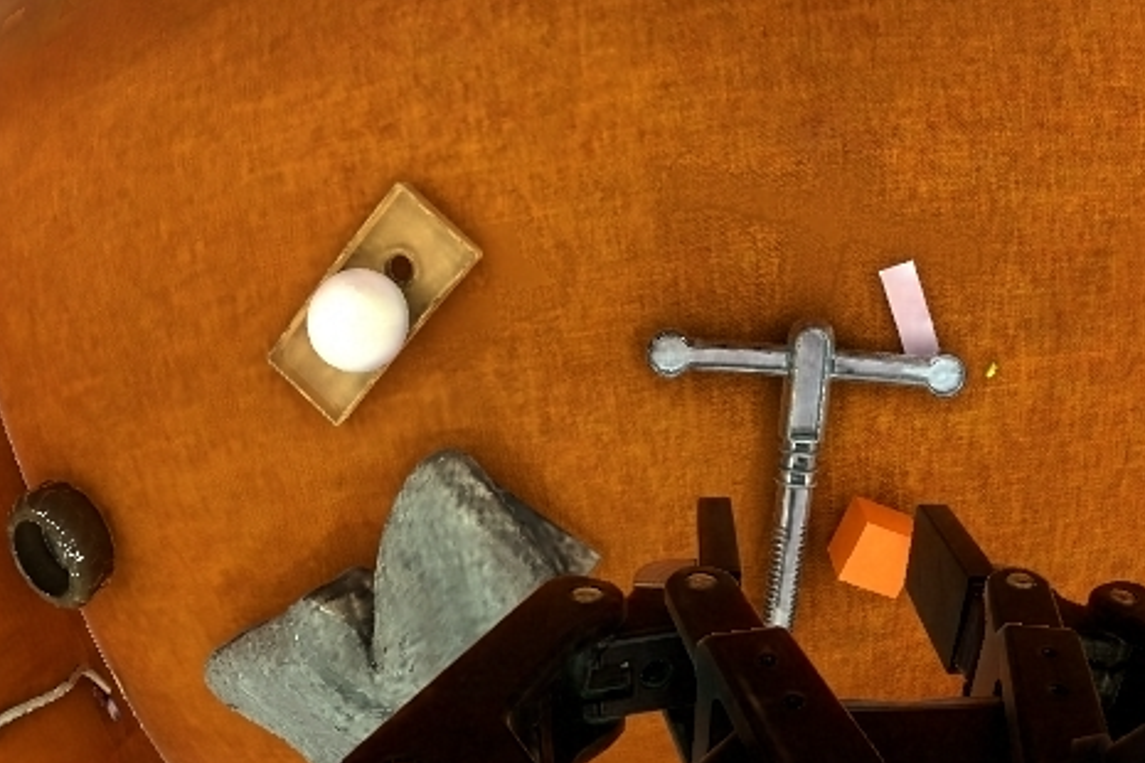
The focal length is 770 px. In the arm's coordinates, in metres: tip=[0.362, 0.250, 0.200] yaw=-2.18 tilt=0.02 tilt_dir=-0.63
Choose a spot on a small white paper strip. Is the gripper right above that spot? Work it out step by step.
Small white paper strip: pixel (919, 331)
Where the gripper would land: (767, 408)
Offset right in the image ≈ 0.053 m
Offset up in the image ≈ 0.034 m
Image right, in the arm's axes = (cos(yaw), sin(yaw)) = (cos(-2.18), sin(-2.18)) = (-0.572, -0.820)
Image up, in the arm's axes = (-sin(yaw), cos(yaw)) = (0.820, -0.572)
Move = offset right · image right + offset up · image up = 0.053 · (-0.572, -0.820) + 0.034 · (0.820, -0.572) = (-0.002, -0.063) m
Goal = tip + move = (0.362, 0.250) + (-0.002, -0.063) = (0.360, 0.187) m
Distance to move = √((-0.002)² + (-0.063)²) = 0.063 m
Lined up (within 0.02 m)? 0.063 ≥ 0.02, so no
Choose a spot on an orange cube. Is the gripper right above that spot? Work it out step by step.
Orange cube: pixel (875, 564)
Where the gripper would land: (767, 408)
Offset right in the image ≈ 0.041 m
Offset up in the image ≈ -0.050 m
Image right, in the arm's axes = (cos(yaw), sin(yaw)) = (cos(-2.18), sin(-2.18)) = (-0.572, -0.820)
Image up, in the arm's axes = (-sin(yaw), cos(yaw)) = (0.820, -0.572)
Move = offset right · image right + offset up · image up = 0.041 · (-0.572, -0.820) + (-0.050) · (0.820, -0.572) = (-0.064, -0.005) m
Goal = tip + move = (0.362, 0.250) + (-0.064, -0.005) = (0.298, 0.245) m
Distance to move = √((-0.064)² + (-0.005)²) = 0.064 m
Lined up (within 0.02 m)? 0.064 ≥ 0.02, so no
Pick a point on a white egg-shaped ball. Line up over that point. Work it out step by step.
White egg-shaped ball: pixel (341, 328)
Where the gripper would land: (767, 408)
Offset right in the image ≈ -0.144 m
Offset up in the image ≈ 0.033 m
Image right, in the arm's axes = (cos(yaw), sin(yaw)) = (cos(-2.18), sin(-2.18)) = (-0.572, -0.820)
Image up, in the arm's axes = (-sin(yaw), cos(yaw)) = (0.820, -0.572)
Move = offset right · image right + offset up · image up = -0.144 · (-0.572, -0.820) + 0.033 · (0.820, -0.572) = (0.109, 0.099) m
Goal = tip + move = (0.362, 0.250) + (0.109, 0.099) = (0.471, 0.349) m
Distance to move = √(0.109² + 0.099²) = 0.147 m
Lined up to begin with (within 0.02 m)? 0.147 ≥ 0.02, so no
